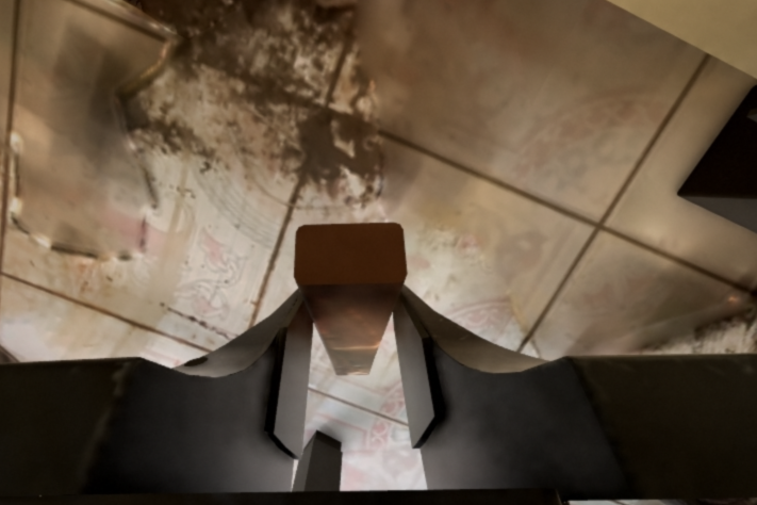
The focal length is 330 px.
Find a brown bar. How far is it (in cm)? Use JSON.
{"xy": [338, 286], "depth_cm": 10.5}
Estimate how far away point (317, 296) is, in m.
0.114
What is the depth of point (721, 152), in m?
0.297
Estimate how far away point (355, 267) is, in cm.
10.5
